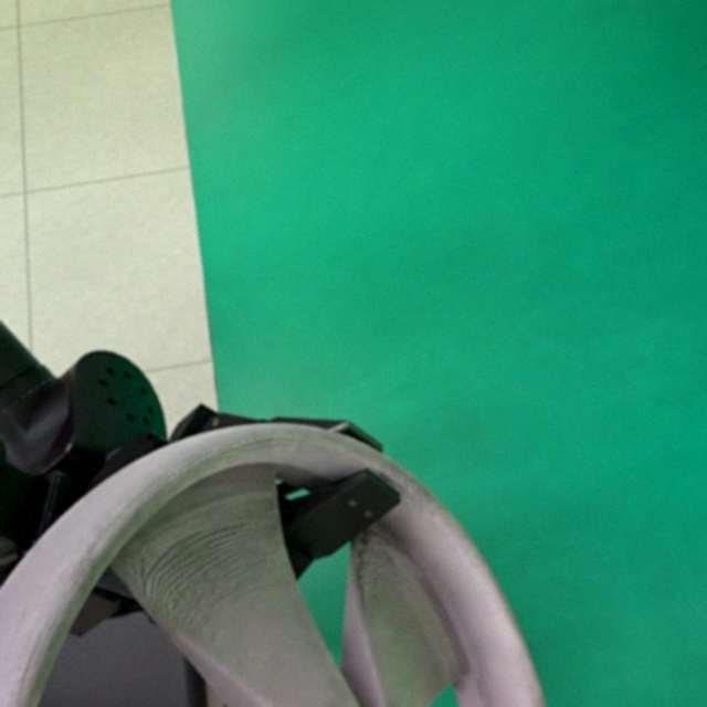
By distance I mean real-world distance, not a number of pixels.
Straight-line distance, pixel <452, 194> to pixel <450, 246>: 5.5 cm.
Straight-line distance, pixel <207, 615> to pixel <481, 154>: 59.0 cm.
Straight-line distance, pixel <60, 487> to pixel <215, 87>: 51.3 cm.
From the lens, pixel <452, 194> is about 76.2 cm away.
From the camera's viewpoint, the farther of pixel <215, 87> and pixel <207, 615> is pixel <215, 87>.
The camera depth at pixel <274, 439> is 31.2 cm.
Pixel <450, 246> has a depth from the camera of 74.3 cm.
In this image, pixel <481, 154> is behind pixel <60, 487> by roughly 36.0 cm.
